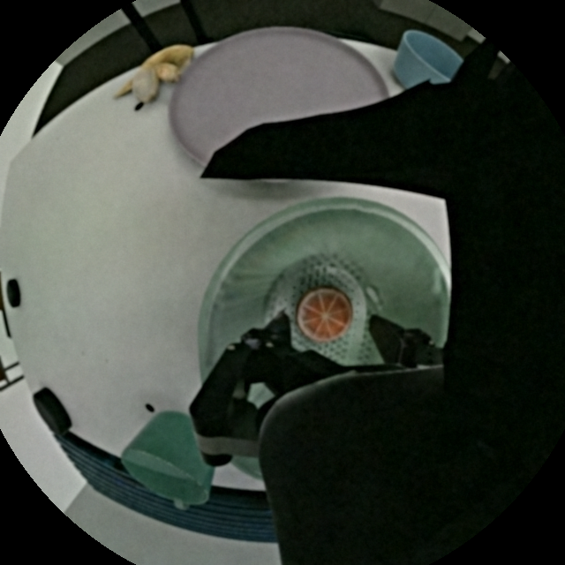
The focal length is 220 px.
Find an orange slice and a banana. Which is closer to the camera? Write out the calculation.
Orange slice: pixel (320, 322), depth ≈ 20.3 cm
Banana: pixel (145, 86), depth ≈ 15.9 cm
Compare the depths: 15.9 < 20.3
Closer to the camera: banana
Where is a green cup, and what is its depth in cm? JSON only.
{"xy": [184, 483], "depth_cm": 19.8}
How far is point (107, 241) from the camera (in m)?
0.218
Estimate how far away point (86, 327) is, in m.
0.235
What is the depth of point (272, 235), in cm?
12.2
